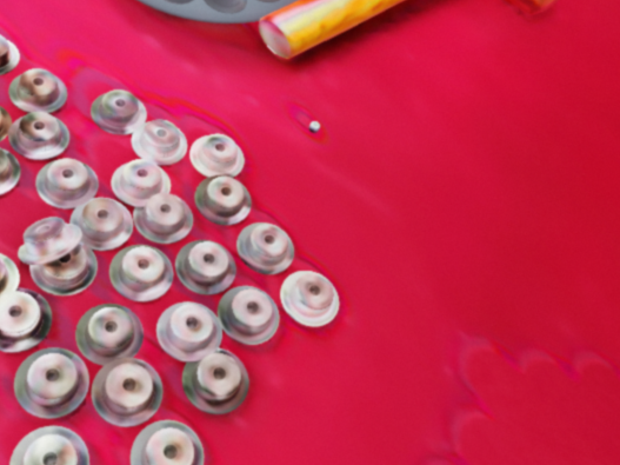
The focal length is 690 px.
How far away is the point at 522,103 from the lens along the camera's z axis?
53.5cm

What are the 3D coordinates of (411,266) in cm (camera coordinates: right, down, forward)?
(6.0, 2.0, 41.8)

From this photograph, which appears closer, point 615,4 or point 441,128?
point 441,128

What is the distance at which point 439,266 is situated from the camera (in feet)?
1.392

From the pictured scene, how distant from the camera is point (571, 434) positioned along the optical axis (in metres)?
0.391

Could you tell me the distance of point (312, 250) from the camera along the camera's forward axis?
40.1 cm

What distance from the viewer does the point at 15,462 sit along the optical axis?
290 mm

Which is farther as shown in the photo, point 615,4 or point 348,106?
point 615,4

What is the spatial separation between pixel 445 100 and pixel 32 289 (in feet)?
1.050

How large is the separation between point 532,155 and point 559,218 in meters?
0.053

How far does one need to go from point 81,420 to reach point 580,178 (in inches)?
14.90

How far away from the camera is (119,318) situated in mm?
332

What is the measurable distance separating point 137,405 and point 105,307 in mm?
52

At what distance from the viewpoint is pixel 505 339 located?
16.18 inches

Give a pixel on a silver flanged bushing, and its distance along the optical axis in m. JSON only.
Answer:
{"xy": [165, 139], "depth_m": 0.396}

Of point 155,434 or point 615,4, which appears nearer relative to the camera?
point 155,434

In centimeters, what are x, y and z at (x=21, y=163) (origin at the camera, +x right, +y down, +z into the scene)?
(-16.1, -3.9, 37.0)

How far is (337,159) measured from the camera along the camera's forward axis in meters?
0.445
